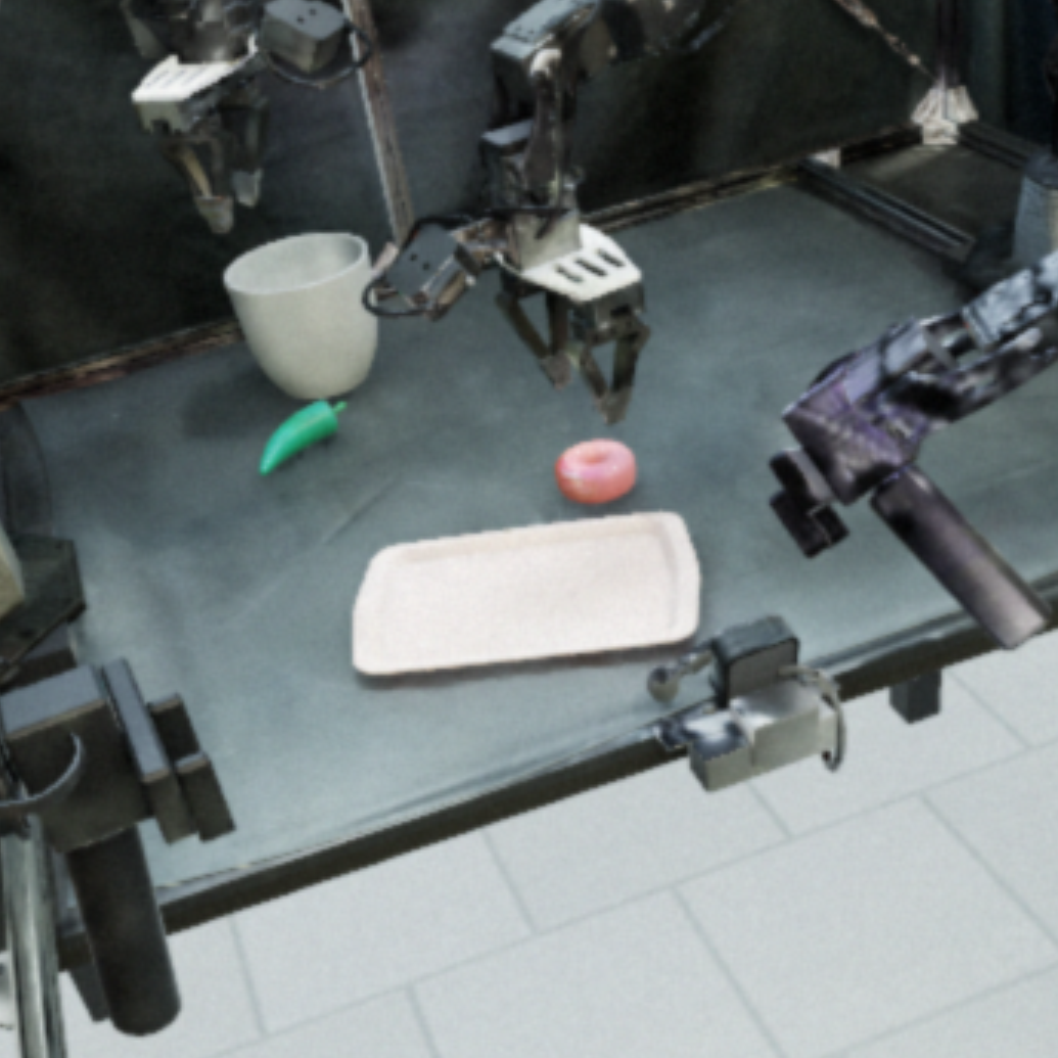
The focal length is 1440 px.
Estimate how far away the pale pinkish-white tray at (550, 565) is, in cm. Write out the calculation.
True size ≈ 23.1 cm
Edges: (353, 612), (699, 573)
Size in the image = √((699 − 353)² + (612 − 573)²) = 348 px
Distance from the camera = focal length × true size / size in the image = 1440 × 23.1 / 348 = 95.6 cm
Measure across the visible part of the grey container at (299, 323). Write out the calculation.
True size ≈ 15.0 cm
Edges: (290, 239), (322, 398)
Size in the image = √((322 − 290)² + (398 − 239)²) = 162 px
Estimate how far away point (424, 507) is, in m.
1.085
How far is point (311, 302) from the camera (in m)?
1.183
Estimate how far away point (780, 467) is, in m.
0.658
